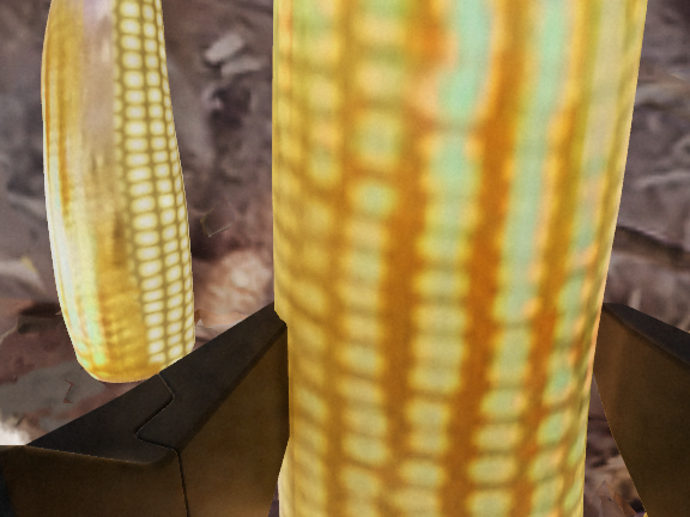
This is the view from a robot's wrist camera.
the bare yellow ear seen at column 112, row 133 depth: 24.5 cm
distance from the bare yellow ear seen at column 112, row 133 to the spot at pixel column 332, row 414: 19.1 cm
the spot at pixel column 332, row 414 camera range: 9.1 cm
